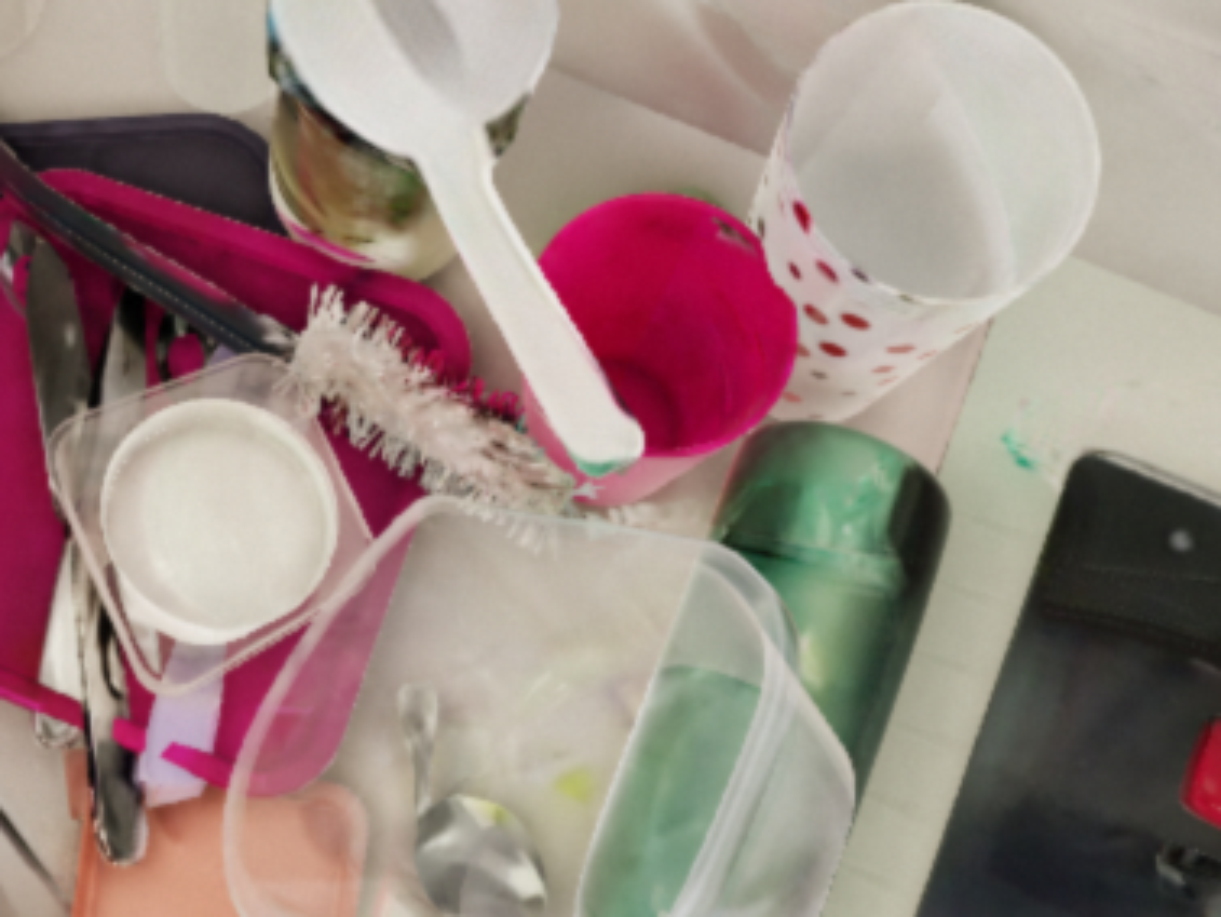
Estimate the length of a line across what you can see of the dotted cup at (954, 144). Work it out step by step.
Actual size ≈ 10.1 cm
Edges: (771, 278), (1063, 65)
Apparent size = sqrt((1063 - 771)^2 + (278 - 65)^2) = 361 px
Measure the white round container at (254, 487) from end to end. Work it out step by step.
Actual size ≈ 7.1 cm
Edges: (165, 408), (271, 621)
Apparent size = sqrt((271 - 165)^2 + (621 - 408)^2) = 238 px
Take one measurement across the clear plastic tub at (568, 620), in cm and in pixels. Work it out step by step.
Actual size ≈ 18.5 cm
Edges: (278, 677), (838, 863)
Apparent size = sqrt((838 - 278)^2 + (863 - 677)^2) = 590 px
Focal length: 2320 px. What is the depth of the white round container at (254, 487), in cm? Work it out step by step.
Distance = focal length * actual size / apparent size = 2320 * 7.1 / 238 = 69.2 cm
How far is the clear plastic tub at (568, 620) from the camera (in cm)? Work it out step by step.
Distance = focal length * actual size / apparent size = 2320 * 18.5 / 590 = 72.7 cm
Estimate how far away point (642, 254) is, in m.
0.729
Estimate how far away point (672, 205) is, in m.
0.701
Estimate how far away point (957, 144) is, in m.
0.723
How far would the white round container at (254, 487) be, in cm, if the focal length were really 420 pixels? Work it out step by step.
Distance = focal length * actual size / apparent size = 420 * 7.1 / 238 = 12.5 cm
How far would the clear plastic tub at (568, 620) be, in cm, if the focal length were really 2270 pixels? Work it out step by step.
Distance = focal length * actual size / apparent size = 2270 * 18.5 / 590 = 71.2 cm
